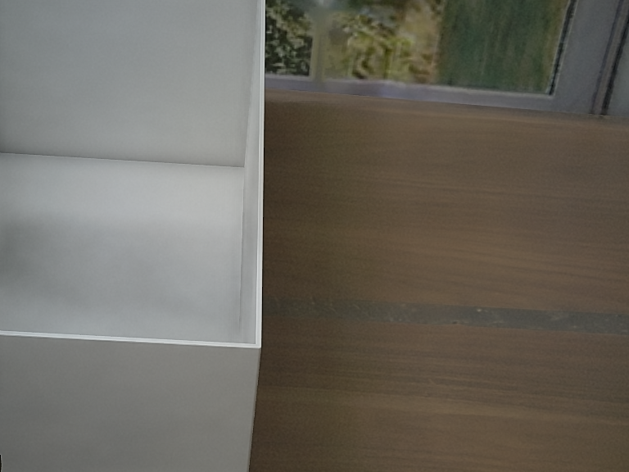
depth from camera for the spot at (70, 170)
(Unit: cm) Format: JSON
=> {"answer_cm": 90.9}
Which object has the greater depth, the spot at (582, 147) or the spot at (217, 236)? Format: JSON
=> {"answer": "spot at (582, 147)"}
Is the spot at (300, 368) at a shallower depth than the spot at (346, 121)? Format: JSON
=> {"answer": true}
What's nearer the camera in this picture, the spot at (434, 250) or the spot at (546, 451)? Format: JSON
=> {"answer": "spot at (546, 451)"}
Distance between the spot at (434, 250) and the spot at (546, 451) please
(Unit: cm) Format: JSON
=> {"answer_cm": 19.2}
